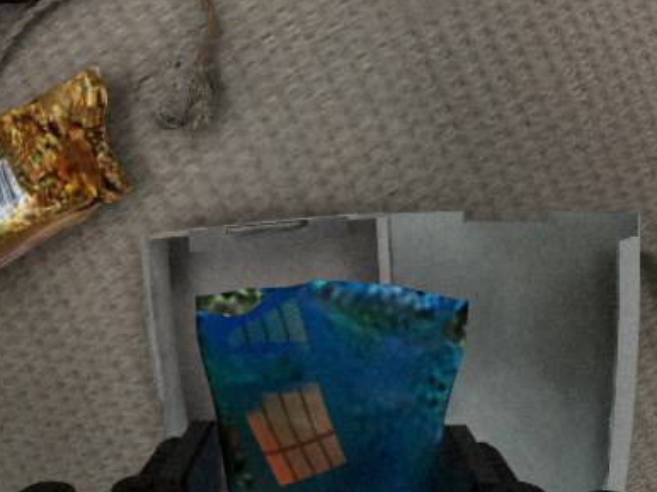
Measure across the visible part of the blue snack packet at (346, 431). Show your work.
Actual size ≈ 5.4 cm
Endpoints: (217, 426), (442, 436)
Size in pixels = √((442 - 217)² + (436 - 426)²) = 225 px
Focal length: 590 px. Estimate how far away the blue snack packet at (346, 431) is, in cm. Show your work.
Distance from the camera = focal length × actual size / size in pixels = 590 × 5.4 / 225 = 14.2 cm
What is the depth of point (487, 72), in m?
0.243
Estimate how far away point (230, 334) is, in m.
0.144
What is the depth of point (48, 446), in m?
0.276
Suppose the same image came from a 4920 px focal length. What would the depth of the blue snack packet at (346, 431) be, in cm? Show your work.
Distance from the camera = focal length × actual size / size in pixels = 4920 × 5.4 / 225 = 118.1 cm
